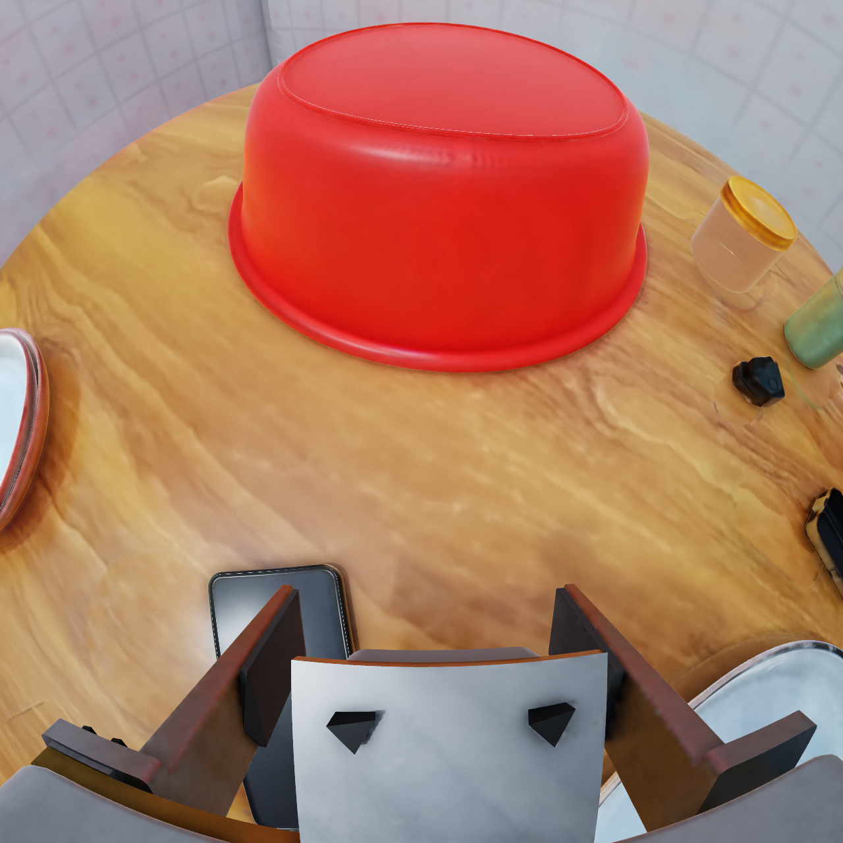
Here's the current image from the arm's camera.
> How far left or right of the fingertips is the jar at (725, 260)? Report lengths in centimetres. Roughly is fine. Use a full sentence.
Compared with the fingertips, the jar at (725, 260) sits off to the side by 28 cm to the right.
> Camera-to-red upturned basin at (422, 263) range? Report lengths in centimetres. Roughly is fine. Use a full sentence.
From the lens, the red upturned basin at (422, 263) is about 23 cm away.
> left or right of the gripper, the green cylindrical container at (822, 308)? Use a full sentence.
Relative to the end effector, the green cylindrical container at (822, 308) falls on the right.
> Could you tell me the side and height adjustment to line the gripper up with the red upturned basin at (422, 263)? Report lengths in centimetres. Roughly is fine. Use a full sentence.
Depth aside, aligning with the red upturned basin at (422, 263) needs a move of 0 cm to the left and 16 cm up.
> how far in front of the tool tip is the green cylindrical container at (822, 308), along the approach
Report lengths in centimetres. Roughly is fine. Use a full sentence.
Measured along the approach axis, the fingertips are short of the green cylindrical container at (822, 308) by 13 cm.
> The jar at (725, 260) — how far ahead of the fingertips along the approach axis? Report lengths in centimetres. Roughly is fine. Use a full sentence.
The remaining forward travel before the fingers are even with the jar at (725, 260) is 18 cm.
> Before grasping the surface at (548, 104), what lateral and vertical alignment move is needed? Report lengths in centimetres. Roughly is fine. Use a full sentence.
Lining the jaws up with the surface at (548, 104) requires a translation of 8 cm to the right and 27 cm up.
> What left-right and up-down translation of the end effector aligns it with the surface at (342, 241), leaving depth alone? Report lengths in centimetres. Roughly is fine. Use a full sentence.
Centering the claw on the surface at (342, 241) means moving it 5 cm to the left and 17 cm up.
